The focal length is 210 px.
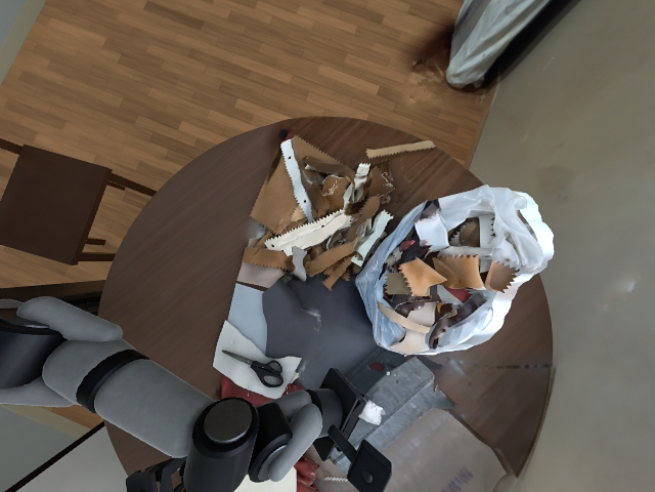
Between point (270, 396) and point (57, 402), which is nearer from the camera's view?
point (57, 402)

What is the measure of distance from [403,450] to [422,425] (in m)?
0.07

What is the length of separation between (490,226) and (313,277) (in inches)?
14.31

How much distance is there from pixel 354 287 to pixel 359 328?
0.312 feet

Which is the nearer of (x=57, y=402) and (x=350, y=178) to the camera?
(x=57, y=402)

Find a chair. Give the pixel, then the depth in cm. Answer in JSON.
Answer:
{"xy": [46, 186], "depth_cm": 85.2}

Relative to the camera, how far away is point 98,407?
8.80 inches

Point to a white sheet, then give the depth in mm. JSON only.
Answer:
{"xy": [236, 342], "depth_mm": 478}

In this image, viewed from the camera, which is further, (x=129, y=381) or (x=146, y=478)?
(x=146, y=478)

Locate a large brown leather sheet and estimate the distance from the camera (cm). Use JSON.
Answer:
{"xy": [270, 213], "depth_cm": 50.5}

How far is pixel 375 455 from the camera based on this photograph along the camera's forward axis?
0.844 ft

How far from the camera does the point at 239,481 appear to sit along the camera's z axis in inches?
8.28

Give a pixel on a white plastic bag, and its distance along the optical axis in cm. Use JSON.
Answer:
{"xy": [465, 330], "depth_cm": 35.0}

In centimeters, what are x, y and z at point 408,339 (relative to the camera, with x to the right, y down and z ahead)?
(14.2, 16.3, 36.1)

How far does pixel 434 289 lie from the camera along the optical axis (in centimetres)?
36.2

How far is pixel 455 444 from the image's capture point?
453 mm

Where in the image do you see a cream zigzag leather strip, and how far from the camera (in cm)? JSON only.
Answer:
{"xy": [285, 239], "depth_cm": 48.4}

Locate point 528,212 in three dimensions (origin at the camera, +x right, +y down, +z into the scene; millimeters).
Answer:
(333, -55, 344)

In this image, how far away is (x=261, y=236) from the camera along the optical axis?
502 millimetres

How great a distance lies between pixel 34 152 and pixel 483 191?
1595mm

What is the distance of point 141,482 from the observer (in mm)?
350

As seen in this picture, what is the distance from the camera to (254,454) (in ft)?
0.75
